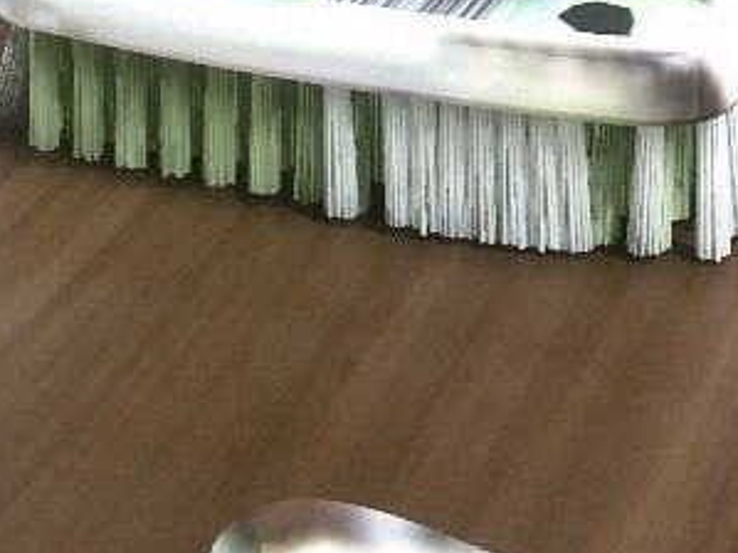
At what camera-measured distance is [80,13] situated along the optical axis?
460 mm

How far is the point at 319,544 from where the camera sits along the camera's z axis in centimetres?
35.8

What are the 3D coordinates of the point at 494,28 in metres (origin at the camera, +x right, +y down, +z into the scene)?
(0.016, -0.031, 0.440)

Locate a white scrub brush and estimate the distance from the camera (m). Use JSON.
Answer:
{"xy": [393, 65], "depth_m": 0.443}

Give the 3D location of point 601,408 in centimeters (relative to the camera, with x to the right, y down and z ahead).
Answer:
(2.7, 1.6, 41.0)

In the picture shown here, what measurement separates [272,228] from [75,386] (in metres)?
0.053

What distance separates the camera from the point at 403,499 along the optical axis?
0.388m

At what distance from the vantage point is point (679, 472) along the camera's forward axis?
395 millimetres

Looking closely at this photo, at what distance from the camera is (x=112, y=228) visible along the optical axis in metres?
0.457

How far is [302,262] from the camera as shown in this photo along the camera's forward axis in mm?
448

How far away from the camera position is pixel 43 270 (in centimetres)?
44.5

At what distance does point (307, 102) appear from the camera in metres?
0.458
